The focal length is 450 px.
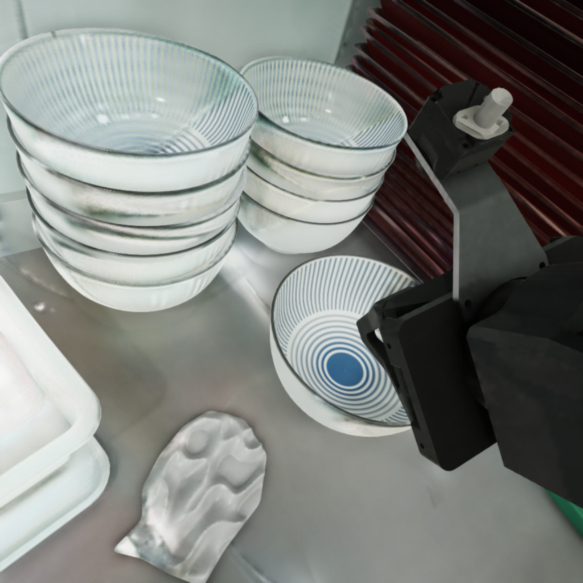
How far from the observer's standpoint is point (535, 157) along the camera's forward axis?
1.189 ft

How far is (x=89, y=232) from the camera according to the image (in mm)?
284

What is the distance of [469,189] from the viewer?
0.559 feet

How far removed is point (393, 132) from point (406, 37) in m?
0.084

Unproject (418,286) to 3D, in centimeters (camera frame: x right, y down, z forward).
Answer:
(5.6, -0.2, 19.7)

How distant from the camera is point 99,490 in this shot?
29.5 centimetres

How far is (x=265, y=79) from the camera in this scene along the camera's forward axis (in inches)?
17.06

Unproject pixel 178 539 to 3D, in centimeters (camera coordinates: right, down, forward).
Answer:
(-7.5, 16.4, 29.4)

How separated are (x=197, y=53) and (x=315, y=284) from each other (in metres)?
0.207

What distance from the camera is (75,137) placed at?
0.323 metres

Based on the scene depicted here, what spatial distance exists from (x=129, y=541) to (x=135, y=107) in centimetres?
31.5

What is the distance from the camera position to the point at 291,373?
302mm

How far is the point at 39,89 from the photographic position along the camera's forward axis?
304mm

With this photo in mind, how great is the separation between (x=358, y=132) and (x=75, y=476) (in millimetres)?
397

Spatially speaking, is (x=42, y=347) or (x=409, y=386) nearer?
(x=409, y=386)

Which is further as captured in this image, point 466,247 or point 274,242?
point 274,242

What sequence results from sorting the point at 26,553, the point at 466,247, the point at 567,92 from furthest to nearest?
the point at 567,92 → the point at 26,553 → the point at 466,247

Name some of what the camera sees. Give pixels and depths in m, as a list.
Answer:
- crumpled aluminium foil [184,528]: 0.297 m
